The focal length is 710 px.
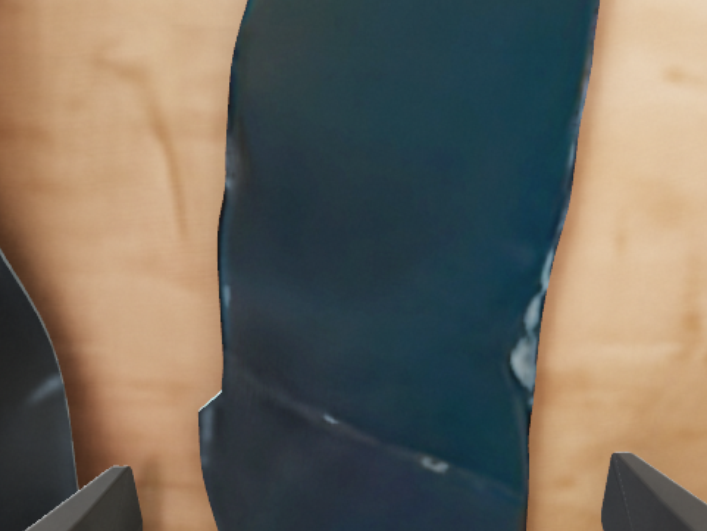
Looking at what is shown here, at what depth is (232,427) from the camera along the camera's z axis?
0.128 m

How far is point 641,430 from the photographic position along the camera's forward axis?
0.125m

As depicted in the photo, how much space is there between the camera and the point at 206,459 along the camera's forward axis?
5.12 inches

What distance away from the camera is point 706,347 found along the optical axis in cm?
12.0

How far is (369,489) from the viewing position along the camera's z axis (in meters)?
0.129

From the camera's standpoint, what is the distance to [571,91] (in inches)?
4.26

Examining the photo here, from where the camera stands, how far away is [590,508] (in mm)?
130

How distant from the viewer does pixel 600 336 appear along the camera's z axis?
0.121 metres

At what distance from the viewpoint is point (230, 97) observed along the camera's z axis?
112 millimetres

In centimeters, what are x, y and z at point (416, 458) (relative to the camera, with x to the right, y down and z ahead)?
(1.1, 3.4, 12.7)
